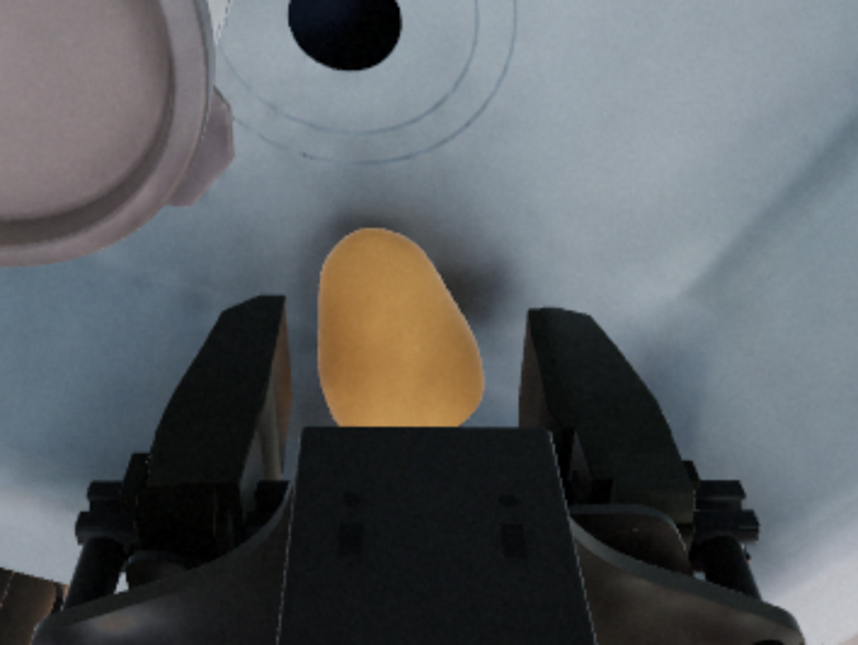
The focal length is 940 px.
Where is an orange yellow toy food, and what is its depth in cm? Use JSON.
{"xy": [405, 374], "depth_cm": 17.2}
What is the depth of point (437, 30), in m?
0.156
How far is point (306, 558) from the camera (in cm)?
8.8
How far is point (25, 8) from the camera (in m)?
0.097
